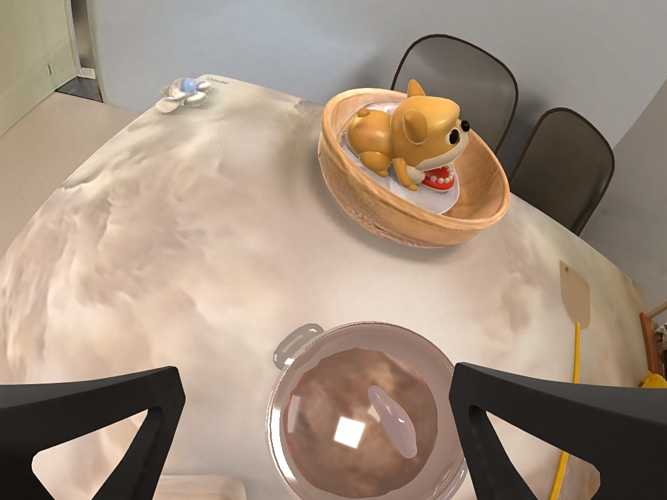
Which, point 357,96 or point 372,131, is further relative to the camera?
point 357,96

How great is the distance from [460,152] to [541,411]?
0.32 metres

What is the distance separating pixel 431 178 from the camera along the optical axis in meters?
0.35

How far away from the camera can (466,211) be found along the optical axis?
38.1cm

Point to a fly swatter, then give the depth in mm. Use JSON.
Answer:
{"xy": [580, 289], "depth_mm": 406}

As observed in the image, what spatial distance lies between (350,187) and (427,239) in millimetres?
93

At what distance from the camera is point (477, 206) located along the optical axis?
1.214ft

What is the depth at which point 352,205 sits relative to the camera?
0.971ft

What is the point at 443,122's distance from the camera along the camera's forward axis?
0.914ft

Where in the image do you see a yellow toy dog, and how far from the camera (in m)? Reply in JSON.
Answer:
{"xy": [419, 157], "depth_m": 0.312}

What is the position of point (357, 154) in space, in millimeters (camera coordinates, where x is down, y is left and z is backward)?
(-118, -30, -349)

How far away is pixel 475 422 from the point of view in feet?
0.21

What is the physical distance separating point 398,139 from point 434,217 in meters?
0.11

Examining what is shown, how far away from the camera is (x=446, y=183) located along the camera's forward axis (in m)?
0.35

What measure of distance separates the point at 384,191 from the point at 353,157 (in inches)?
4.03

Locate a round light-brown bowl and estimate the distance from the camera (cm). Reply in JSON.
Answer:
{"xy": [385, 215], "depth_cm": 27.8}

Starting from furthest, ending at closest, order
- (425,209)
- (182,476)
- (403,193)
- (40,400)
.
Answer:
1. (403,193)
2. (425,209)
3. (182,476)
4. (40,400)

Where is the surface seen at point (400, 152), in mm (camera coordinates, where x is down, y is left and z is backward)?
(-113, -78, -319)

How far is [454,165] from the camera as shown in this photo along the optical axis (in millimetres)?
422
